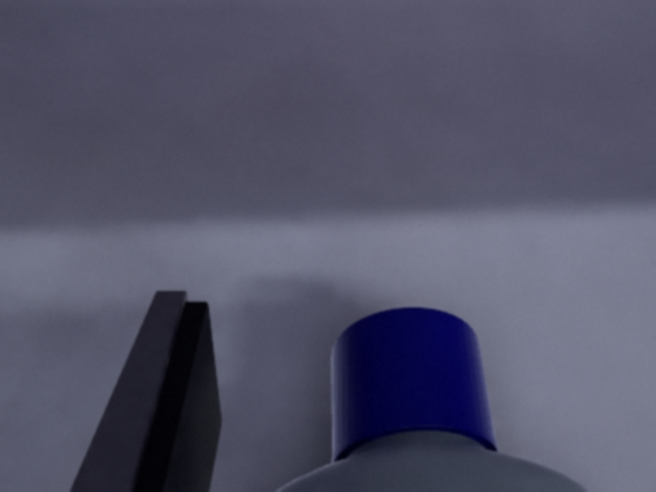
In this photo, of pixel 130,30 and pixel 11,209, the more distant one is pixel 130,30.
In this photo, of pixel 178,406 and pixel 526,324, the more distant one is pixel 526,324.
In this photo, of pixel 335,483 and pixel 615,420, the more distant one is pixel 615,420.
